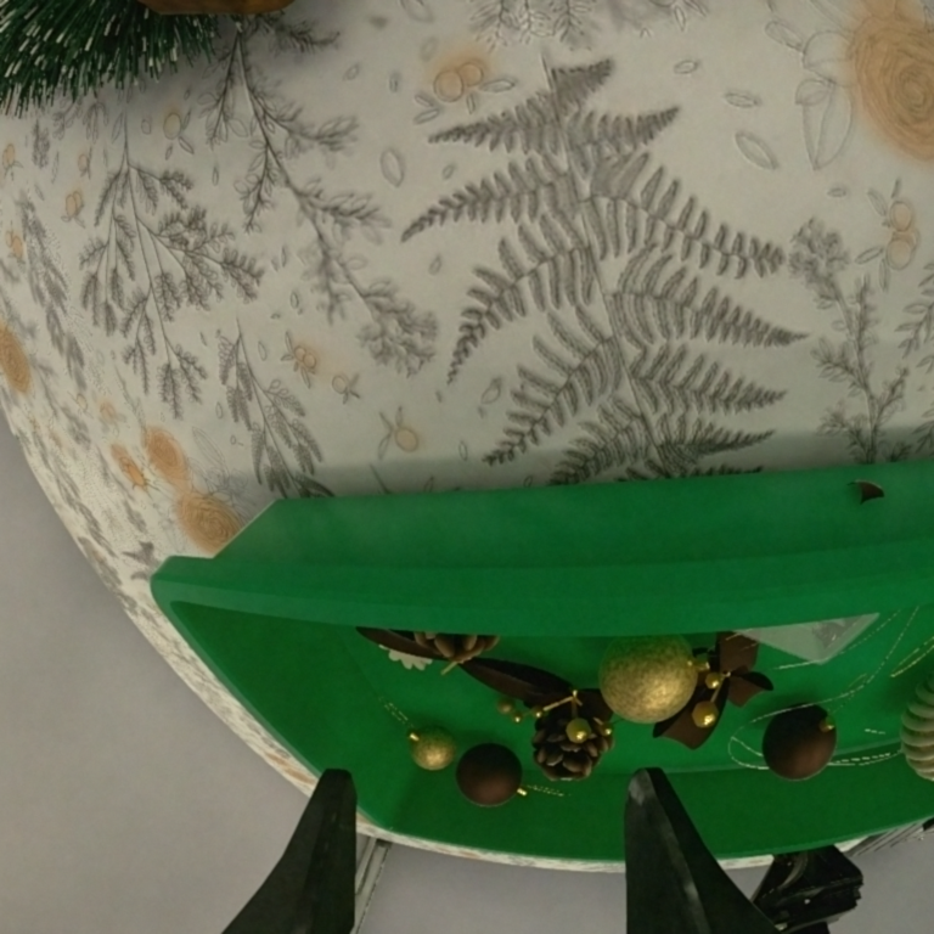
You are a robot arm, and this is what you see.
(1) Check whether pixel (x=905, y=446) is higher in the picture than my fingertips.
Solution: Yes.
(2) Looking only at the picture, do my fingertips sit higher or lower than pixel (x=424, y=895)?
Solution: The fingertips are higher in the picture.
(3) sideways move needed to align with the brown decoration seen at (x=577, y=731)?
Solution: Close to 4 centimetres right.
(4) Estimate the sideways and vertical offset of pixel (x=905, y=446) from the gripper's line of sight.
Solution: 14 centimetres right and 8 centimetres up should do it.
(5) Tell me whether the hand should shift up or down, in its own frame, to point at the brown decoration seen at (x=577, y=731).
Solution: For pointing at the brown decoration seen at (x=577, y=731), the required vertical shift in gripper coordinates is down.
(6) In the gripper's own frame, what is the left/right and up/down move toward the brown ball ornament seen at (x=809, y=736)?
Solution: The sideways and vertical offset from the gripper's axis to the brown ball ornament seen at (x=809, y=736) is 15 centimetres right and 6 centimetres down.
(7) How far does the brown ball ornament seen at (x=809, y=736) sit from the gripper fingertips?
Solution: Estimated at 17 centimetres.
